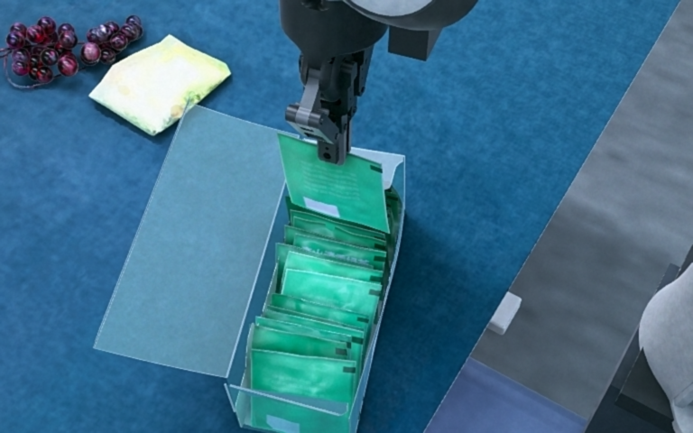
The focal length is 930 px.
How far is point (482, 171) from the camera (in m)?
0.918
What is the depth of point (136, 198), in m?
0.910
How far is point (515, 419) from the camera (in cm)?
112.7
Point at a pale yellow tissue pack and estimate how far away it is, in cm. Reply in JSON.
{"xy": [153, 83], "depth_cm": 95.6}
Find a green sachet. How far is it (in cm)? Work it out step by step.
Pixel: (336, 234)
Edges: (293, 220), (385, 246)
Apparent span = √((385 − 293)² + (246 − 220)²) = 96 px
Physical span ≈ 8.4 cm
Depth = focal length × physical span / apparent span = 930 × 8.4 / 96 = 81.4 cm
